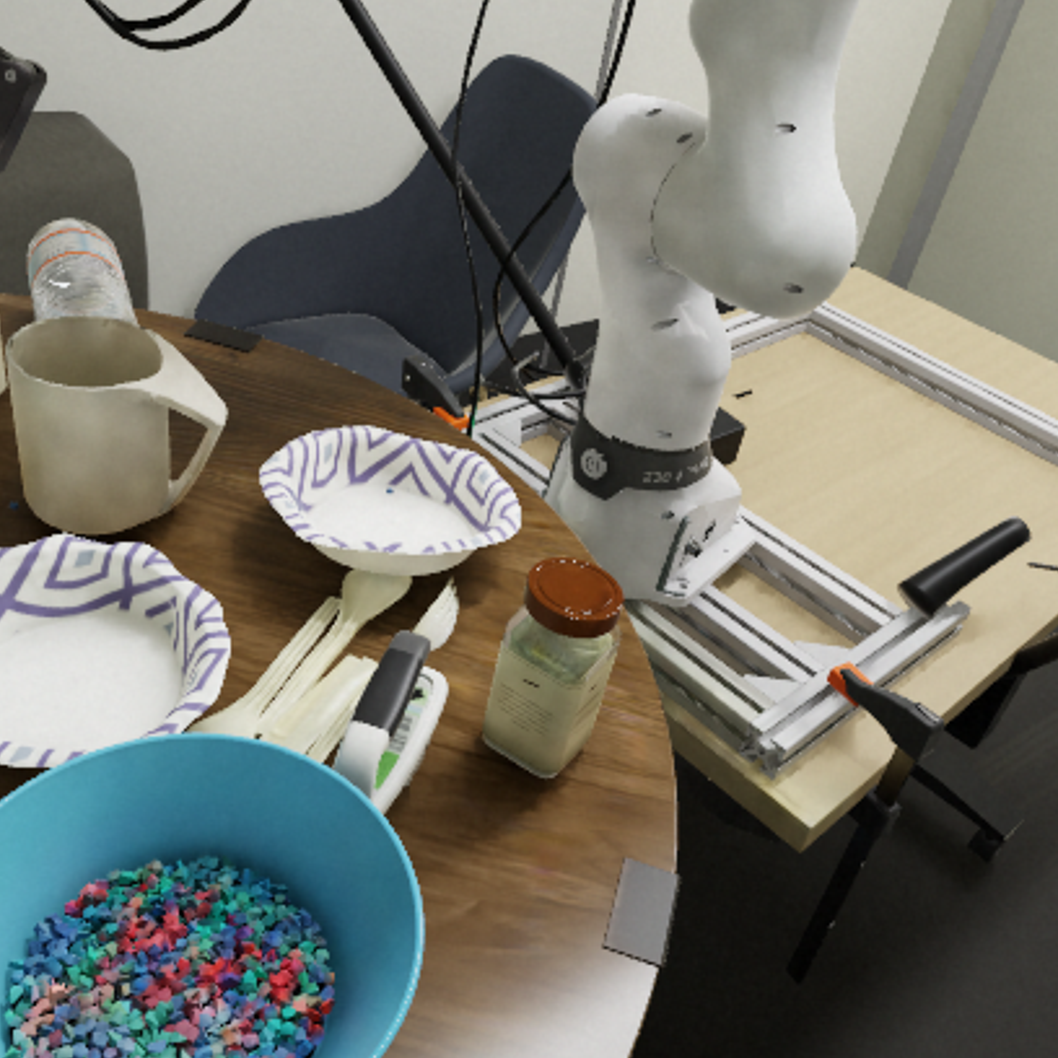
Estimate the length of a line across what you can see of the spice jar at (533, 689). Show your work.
Actual size ≈ 5.3 cm
Edges: (492, 679), (598, 706)
Size in the image = √((598 - 492)² + (706 - 679)²) = 109 px
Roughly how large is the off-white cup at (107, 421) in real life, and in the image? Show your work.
Actual size ≈ 11.1 cm
Edges: (15, 434), (225, 405)
Size in the image = √((225 - 15)² + (434 - 405)²) = 212 px
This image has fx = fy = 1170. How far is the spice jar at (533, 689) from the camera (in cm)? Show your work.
Distance from the camera = focal length · actual size / size in the image = 1170 · 5.3 / 109 = 56.9 cm
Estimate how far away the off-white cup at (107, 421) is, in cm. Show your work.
Distance from the camera = focal length · actual size / size in the image = 1170 · 11.1 / 212 = 61.3 cm
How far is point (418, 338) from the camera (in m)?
2.342
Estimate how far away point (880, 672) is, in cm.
101.2
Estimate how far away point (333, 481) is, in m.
0.730
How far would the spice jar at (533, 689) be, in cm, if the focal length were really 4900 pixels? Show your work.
Distance from the camera = focal length · actual size / size in the image = 4900 · 5.3 / 109 = 238.3 cm
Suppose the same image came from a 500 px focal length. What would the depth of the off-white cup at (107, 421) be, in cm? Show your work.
Distance from the camera = focal length · actual size / size in the image = 500 · 11.1 / 212 = 26.2 cm
